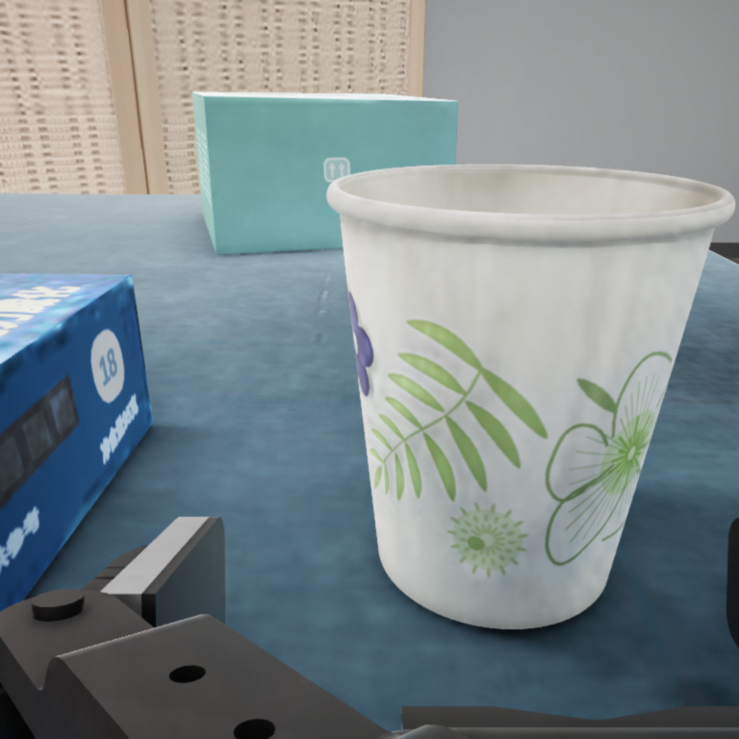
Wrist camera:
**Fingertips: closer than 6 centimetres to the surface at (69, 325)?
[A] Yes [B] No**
[B] No

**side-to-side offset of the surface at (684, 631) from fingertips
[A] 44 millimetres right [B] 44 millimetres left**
[A] 44 millimetres right

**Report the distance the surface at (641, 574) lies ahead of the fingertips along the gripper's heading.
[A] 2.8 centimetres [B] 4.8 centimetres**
[A] 2.8 centimetres

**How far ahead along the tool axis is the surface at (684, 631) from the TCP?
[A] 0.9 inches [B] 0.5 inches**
[B] 0.5 inches

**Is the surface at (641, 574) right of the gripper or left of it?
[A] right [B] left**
[A] right

